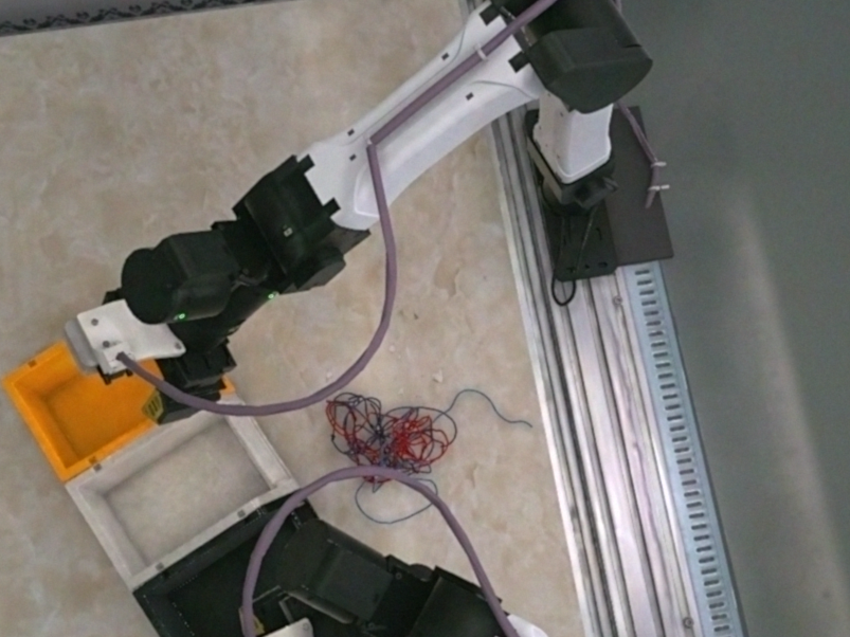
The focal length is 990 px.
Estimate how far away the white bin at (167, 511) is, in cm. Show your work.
Real size ≈ 18.4 cm
Edge pixels: (96, 536), (263, 434)
Size in the image = √((263 − 96)² + (536 − 434)²) = 196 px
Distance = focal length × real size ÷ size in the image = 990 × 18.4 ÷ 196 = 92.9 cm
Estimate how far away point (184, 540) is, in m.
1.006
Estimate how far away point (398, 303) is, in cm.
107.1
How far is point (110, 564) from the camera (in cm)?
99.9
